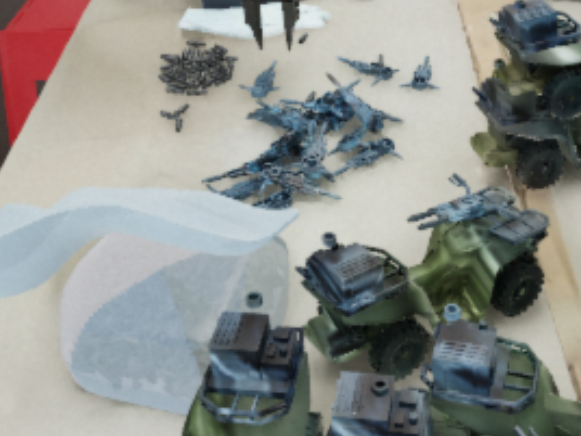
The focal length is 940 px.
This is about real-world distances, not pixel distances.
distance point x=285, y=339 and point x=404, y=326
0.11 m

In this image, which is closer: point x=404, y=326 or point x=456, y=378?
point x=456, y=378

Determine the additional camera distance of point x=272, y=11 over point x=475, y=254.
0.52 m

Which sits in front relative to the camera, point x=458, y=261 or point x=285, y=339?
point x=285, y=339

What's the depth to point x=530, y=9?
0.77 m

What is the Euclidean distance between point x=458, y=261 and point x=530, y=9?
0.23 m

